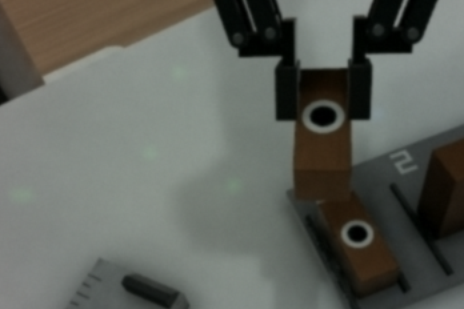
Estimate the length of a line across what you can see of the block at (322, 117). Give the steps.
Physical size ≈ 4.8 cm
Opposite edges: (322, 67), (322, 200)
Size in pixels = 200 - 67 = 133 px
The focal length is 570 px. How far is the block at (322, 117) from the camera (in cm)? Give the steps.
Depth = focal length * physical size / size in pixels = 570 * 4.8 / 133 = 20.6 cm
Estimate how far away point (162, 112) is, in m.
0.344
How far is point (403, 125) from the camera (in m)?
0.316
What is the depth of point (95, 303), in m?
0.263
